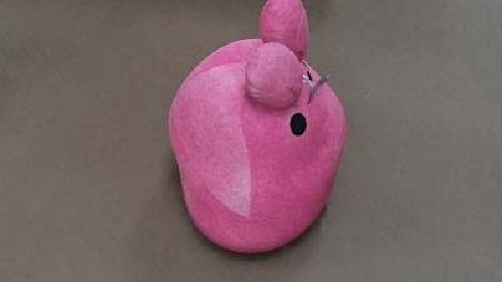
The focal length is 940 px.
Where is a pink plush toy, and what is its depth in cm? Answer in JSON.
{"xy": [249, 144], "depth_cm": 78.1}
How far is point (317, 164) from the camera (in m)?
0.812
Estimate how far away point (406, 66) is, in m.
1.026
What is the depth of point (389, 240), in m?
0.839
